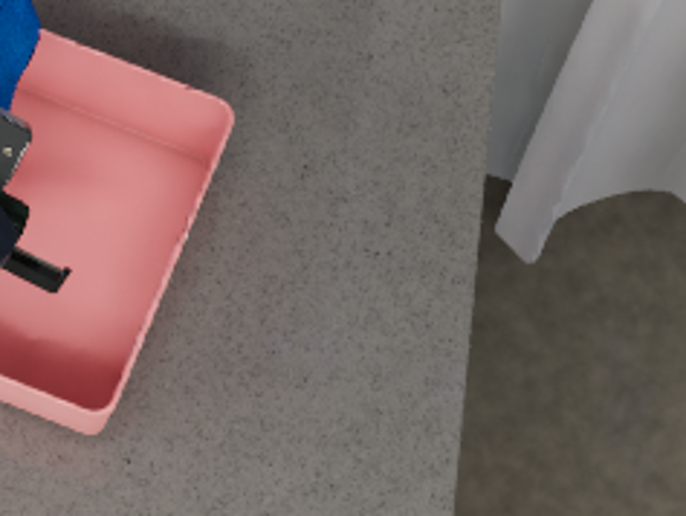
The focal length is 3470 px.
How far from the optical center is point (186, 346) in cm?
238.8

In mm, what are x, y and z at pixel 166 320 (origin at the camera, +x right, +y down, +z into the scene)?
(-122, 43, 2392)

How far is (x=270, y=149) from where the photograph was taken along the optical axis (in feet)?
7.985

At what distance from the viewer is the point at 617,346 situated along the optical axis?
3.250 metres

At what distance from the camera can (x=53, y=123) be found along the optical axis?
7.952 feet

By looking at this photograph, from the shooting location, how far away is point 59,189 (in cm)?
241.0

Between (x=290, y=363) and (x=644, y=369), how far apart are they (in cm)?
91.1

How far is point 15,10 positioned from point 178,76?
0.257m

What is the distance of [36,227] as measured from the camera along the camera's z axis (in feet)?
7.878

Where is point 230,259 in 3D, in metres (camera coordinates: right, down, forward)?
(-0.078, 0.001, 2.409)

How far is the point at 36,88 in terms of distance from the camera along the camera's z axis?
2423 mm

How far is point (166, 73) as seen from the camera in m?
2.444

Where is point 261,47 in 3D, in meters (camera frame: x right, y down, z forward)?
(-0.057, -0.148, 2.455)

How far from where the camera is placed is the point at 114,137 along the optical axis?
2424mm
